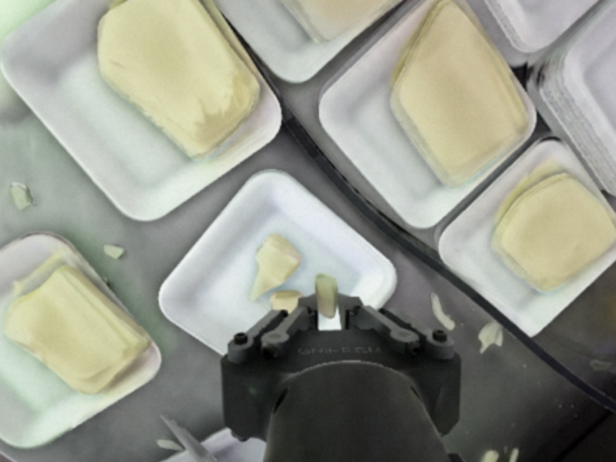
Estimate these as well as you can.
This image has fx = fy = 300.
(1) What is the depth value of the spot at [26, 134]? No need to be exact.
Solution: 22 centimeters
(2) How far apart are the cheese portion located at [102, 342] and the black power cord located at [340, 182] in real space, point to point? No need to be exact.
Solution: 22 centimeters
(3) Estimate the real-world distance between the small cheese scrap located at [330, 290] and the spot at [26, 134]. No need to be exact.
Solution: 25 centimeters
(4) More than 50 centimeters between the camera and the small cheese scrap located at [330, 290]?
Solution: no
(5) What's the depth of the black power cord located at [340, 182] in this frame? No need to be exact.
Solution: 24 centimeters
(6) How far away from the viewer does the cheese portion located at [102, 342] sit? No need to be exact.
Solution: 23 centimeters
